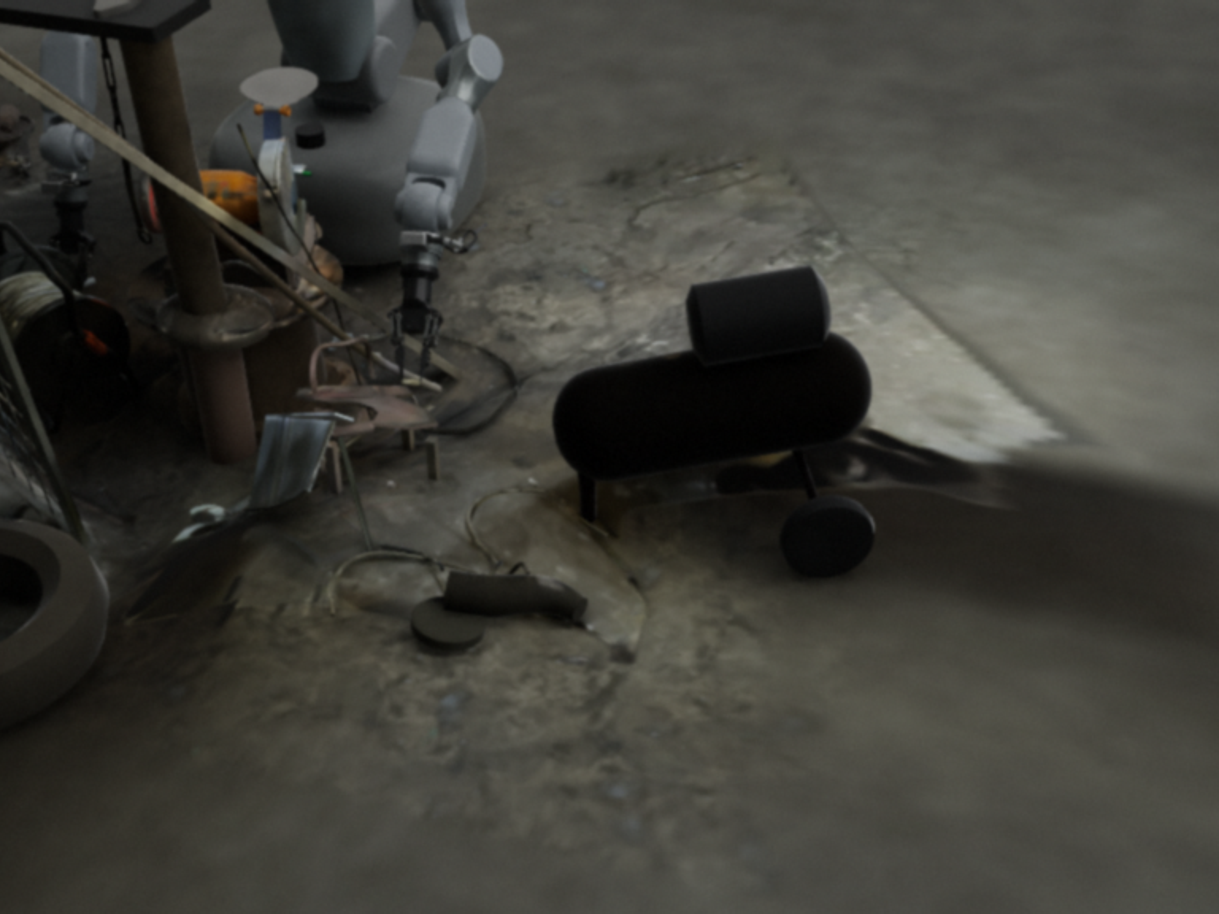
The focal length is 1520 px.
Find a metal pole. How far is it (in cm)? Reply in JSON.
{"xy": [200, 291], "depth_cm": 253.1}
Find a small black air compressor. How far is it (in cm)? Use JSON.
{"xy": [781, 362], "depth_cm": 228.7}
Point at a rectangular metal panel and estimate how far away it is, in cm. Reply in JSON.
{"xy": [284, 460], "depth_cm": 248.5}
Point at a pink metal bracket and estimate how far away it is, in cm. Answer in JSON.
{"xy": [392, 411], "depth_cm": 254.5}
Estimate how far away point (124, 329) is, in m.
2.798
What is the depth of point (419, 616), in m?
2.206
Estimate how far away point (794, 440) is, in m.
2.315
